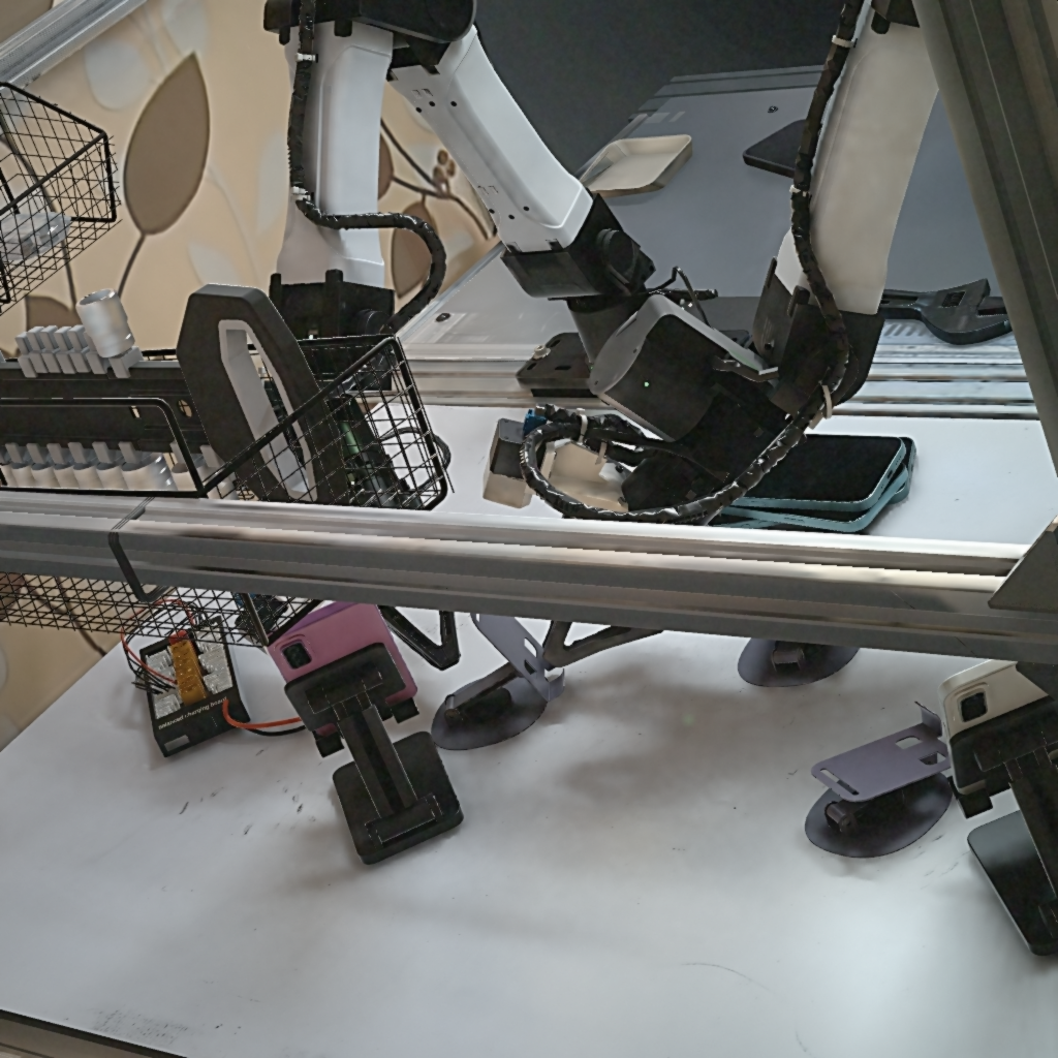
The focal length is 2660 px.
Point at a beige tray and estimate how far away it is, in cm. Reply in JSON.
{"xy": [615, 177], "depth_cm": 248.1}
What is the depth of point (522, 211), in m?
1.987
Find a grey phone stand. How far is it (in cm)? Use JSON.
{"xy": [515, 708], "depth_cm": 176.1}
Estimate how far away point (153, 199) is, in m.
2.147
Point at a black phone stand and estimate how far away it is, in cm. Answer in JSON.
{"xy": [417, 805], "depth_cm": 166.1}
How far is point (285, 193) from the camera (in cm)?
225.9
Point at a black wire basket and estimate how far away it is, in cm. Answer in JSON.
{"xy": [82, 122], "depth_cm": 187.1}
